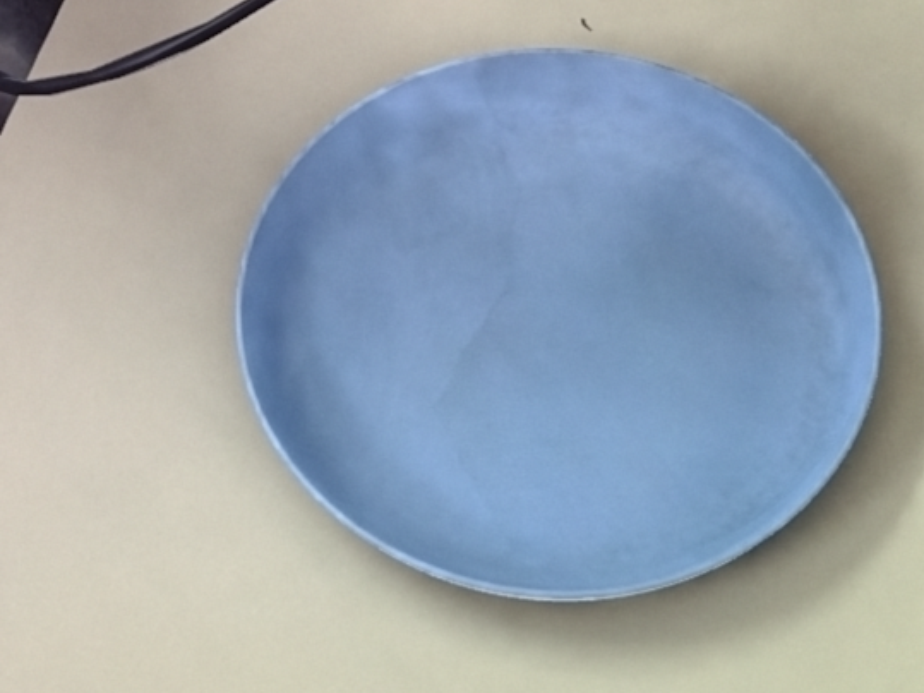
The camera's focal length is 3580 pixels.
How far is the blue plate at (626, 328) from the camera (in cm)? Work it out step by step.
Real span ≈ 19.2 cm
Edge pixels: (236, 324), (880, 324)
Apparent span = 880 - 236 = 644 px
Distance from the camera = focal length × real span / apparent span = 3580 × 19.2 / 644 = 106.7 cm
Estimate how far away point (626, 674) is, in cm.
102.8
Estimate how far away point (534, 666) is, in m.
1.03
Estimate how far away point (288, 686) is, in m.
1.02
